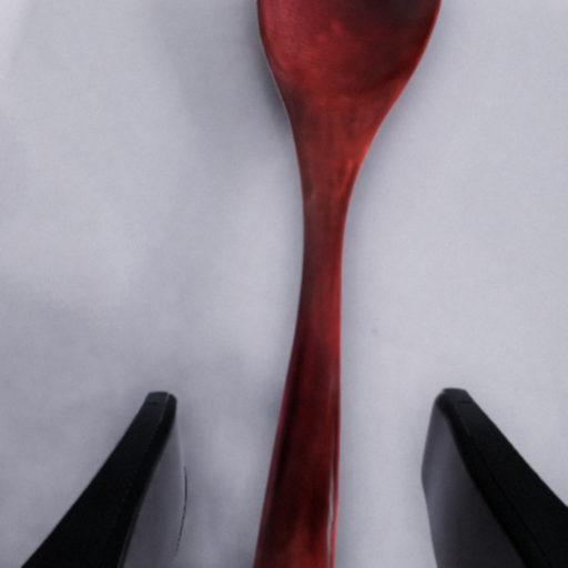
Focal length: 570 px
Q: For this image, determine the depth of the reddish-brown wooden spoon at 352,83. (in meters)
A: 0.130
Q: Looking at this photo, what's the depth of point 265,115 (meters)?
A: 0.137
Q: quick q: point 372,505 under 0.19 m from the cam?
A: yes
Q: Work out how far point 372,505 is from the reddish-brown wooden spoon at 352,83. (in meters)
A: 0.092
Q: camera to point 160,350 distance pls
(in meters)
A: 0.126
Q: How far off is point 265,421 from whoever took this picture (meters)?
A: 0.122
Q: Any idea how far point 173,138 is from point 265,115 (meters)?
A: 0.023
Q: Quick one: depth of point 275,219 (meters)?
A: 0.132
